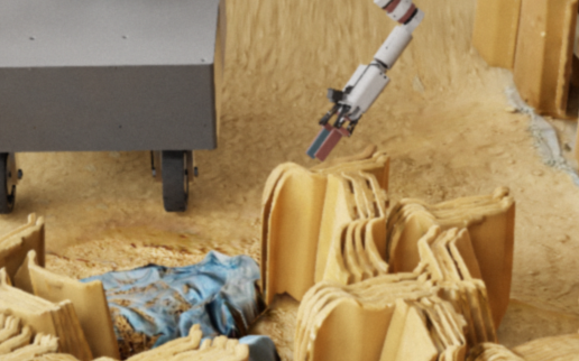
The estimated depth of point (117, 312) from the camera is 4.02 m.
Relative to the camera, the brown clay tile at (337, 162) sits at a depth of 3.91 m.
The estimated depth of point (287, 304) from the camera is 4.05 m.
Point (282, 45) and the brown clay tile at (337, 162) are 1.15 m apart.
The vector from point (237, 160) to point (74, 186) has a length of 0.36 m.
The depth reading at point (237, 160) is 4.53 m.
